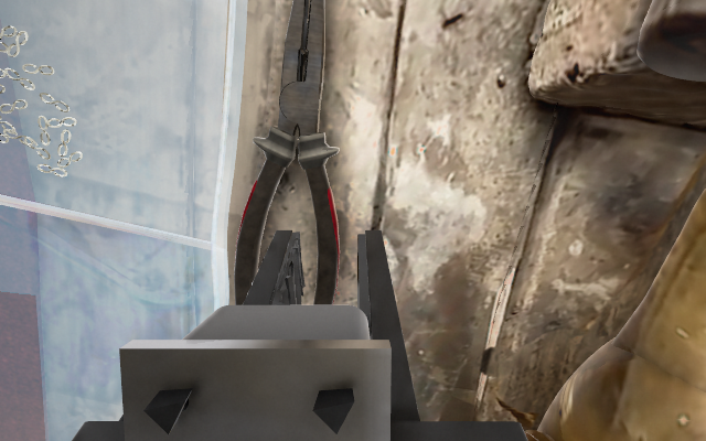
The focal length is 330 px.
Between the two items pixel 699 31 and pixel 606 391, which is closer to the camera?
pixel 699 31

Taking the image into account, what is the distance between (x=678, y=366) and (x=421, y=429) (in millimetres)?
123

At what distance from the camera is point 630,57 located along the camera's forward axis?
0.326 feet

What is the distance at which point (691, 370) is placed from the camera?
11.9 centimetres

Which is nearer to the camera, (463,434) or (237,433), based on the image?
(237,433)

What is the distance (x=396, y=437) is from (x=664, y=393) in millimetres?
120

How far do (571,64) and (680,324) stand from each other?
0.344 ft

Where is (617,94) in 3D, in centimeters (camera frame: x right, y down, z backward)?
(10.0, -4.8, -12.7)

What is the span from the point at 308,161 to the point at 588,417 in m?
0.16

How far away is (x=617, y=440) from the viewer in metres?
0.12

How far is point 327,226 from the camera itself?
16.5 centimetres

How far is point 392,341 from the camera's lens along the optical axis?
3.35 inches

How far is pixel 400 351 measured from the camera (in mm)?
82

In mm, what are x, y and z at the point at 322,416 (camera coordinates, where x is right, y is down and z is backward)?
(-3, 19, -32)

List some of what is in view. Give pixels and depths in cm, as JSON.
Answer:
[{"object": "needle nose pliers", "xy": [295, 92], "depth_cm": 15.1}]

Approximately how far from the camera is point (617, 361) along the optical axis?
0.14 meters

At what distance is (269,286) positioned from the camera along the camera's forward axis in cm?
10.4

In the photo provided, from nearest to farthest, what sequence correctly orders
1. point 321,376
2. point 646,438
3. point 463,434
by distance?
point 321,376 → point 463,434 → point 646,438
